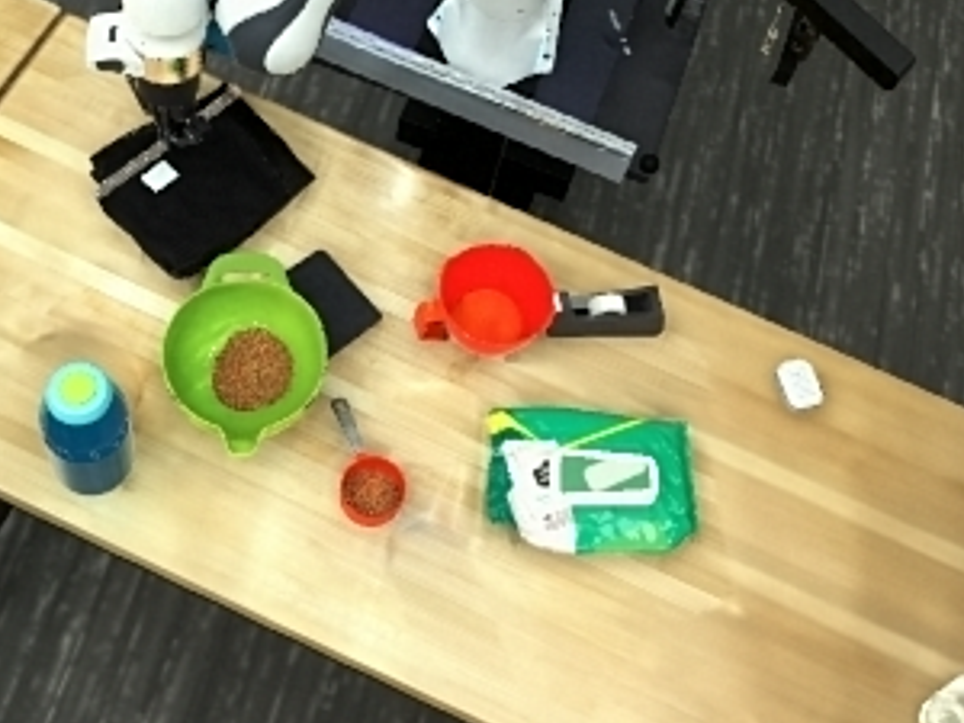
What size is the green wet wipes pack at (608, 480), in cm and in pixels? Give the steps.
True span: about 24.4 cm
Opposite edges: (488, 476), (693, 483)
Span in the image = sqrt((693 - 488)^2 + (483 - 476)^2) = 205 px
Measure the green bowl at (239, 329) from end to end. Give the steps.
True span: about 19.4 cm
Opposite edges: (183, 412), (300, 295)
Span in the image = sqrt((300 - 183)^2 + (412 - 295)^2) = 165 px
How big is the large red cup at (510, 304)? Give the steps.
True span: about 14.0 cm
Opposite edges: (440, 286), (551, 315)
Span in the image = sqrt((551 - 440)^2 + (315 - 286)^2) = 115 px
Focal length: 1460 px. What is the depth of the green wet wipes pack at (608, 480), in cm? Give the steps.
Distance = focal length * true span / span in the image = 1460 * 24.4 / 205 = 173.8 cm
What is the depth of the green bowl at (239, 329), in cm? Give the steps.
Distance = focal length * true span / span in the image = 1460 * 19.4 / 165 = 171.7 cm
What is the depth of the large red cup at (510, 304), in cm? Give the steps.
Distance = focal length * true span / span in the image = 1460 * 14.0 / 115 = 177.7 cm
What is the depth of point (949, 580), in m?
1.726
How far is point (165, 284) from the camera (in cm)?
177.2
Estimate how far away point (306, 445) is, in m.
1.696
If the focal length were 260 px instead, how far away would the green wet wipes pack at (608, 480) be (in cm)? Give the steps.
Distance = focal length * true span / span in the image = 260 * 24.4 / 205 = 30.9 cm
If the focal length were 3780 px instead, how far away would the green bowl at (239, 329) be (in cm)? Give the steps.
Distance = focal length * true span / span in the image = 3780 * 19.4 / 165 = 444.4 cm
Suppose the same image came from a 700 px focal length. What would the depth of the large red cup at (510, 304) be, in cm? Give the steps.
Distance = focal length * true span / span in the image = 700 * 14.0 / 115 = 85.2 cm
